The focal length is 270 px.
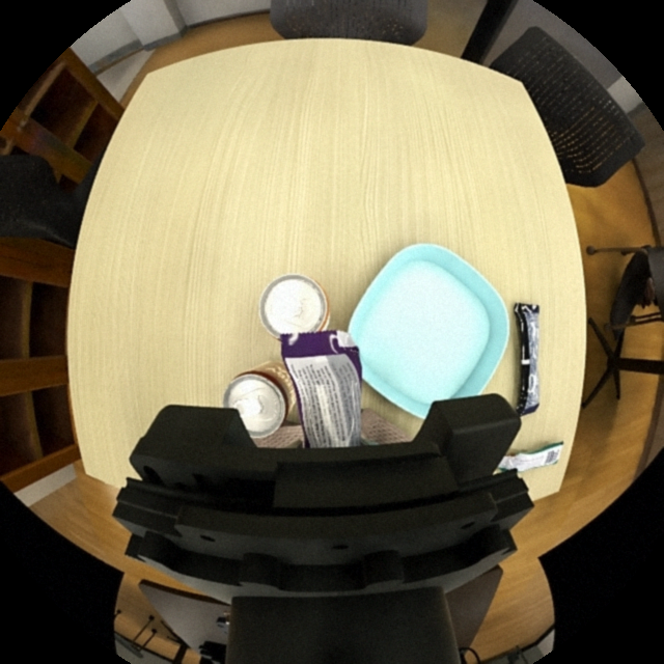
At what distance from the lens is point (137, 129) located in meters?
0.311

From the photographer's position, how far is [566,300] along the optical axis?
31.3 centimetres

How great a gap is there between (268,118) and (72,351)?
0.506m

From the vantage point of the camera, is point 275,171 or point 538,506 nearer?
point 275,171

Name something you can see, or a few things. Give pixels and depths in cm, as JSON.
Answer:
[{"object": "purple protein bar", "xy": [317, 367], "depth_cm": 14.6}, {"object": "dark gray chair", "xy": [564, 163], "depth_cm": 47.0}, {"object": "light blue dish", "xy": [427, 340], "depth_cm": 30.6}, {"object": "snack bar", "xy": [521, 312], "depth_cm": 30.2}]

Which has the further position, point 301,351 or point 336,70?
point 336,70

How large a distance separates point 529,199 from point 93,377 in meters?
0.765

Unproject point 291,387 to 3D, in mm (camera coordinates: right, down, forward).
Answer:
(-38, 51, 241)

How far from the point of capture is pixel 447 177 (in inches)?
12.33

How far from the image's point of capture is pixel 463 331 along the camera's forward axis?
30.7cm

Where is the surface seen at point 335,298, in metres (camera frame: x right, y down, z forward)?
(0.004, -0.039, 0.311)

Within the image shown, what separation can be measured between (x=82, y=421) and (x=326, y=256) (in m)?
0.501

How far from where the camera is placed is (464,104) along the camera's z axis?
1.034 ft

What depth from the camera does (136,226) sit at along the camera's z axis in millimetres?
310

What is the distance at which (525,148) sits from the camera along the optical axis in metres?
0.315

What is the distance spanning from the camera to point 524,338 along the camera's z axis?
0.965ft

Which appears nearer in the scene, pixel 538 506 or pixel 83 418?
pixel 83 418

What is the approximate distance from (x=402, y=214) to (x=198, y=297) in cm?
28.1
